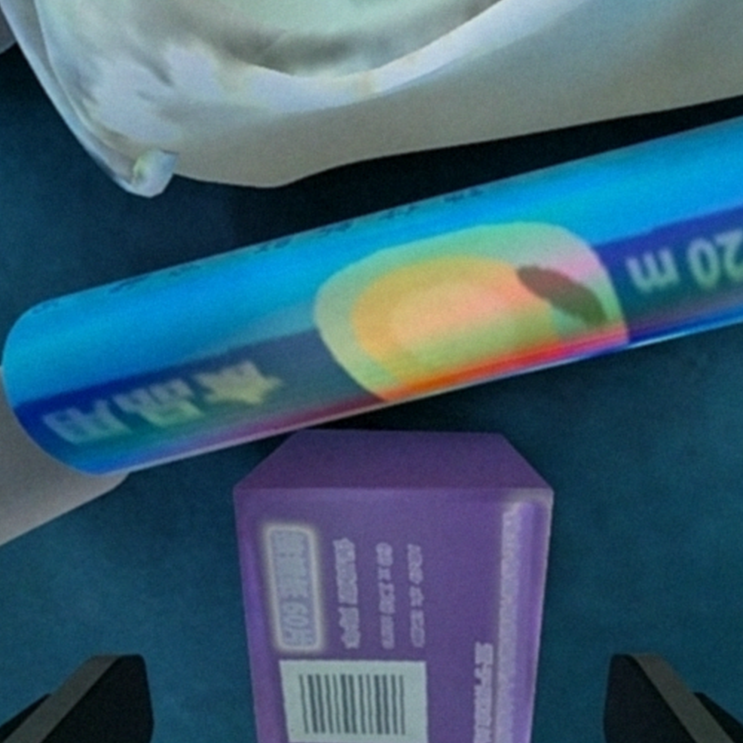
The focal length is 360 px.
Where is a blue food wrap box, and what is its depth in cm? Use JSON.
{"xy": [633, 281], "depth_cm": 6.8}
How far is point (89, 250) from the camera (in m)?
0.108
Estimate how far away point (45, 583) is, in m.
0.129
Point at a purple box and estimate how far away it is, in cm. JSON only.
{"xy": [385, 556], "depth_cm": 7.6}
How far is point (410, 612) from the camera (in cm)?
7.8
